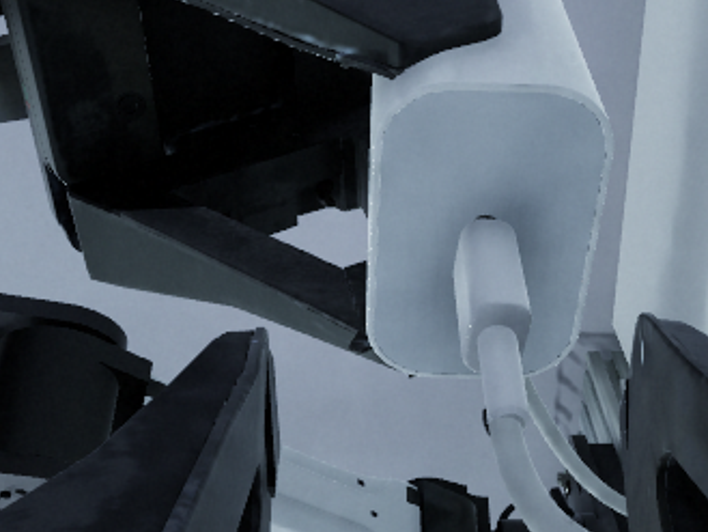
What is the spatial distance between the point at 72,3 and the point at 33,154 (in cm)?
58.3

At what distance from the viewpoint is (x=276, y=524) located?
1.742 feet

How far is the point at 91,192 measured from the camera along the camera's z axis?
6.95 inches

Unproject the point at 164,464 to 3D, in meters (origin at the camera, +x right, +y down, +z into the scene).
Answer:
(-0.013, 0.013, 0.069)

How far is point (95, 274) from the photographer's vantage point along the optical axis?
7.33 inches

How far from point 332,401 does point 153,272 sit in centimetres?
66.0

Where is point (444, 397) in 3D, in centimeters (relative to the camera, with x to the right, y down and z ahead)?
(7.3, 10.6, 81.7)

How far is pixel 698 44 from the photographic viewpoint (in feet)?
1.773

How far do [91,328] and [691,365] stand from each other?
0.433 meters

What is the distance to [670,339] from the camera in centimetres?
9.2

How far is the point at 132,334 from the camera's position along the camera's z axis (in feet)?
2.601

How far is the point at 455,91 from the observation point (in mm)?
107

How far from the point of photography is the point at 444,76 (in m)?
0.107

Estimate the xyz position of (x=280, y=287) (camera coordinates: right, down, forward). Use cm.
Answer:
(-1.1, 0.3, 14.8)

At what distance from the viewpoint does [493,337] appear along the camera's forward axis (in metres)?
0.102
